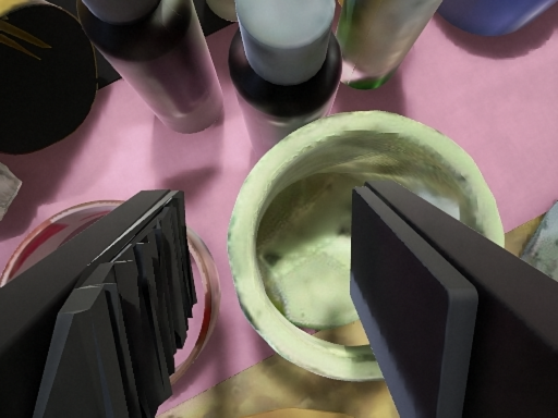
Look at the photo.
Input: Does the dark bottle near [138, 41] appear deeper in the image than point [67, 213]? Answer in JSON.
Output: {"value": false}
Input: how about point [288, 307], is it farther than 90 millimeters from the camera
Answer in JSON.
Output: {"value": true}
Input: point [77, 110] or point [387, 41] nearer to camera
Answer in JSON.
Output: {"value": "point [387, 41]"}
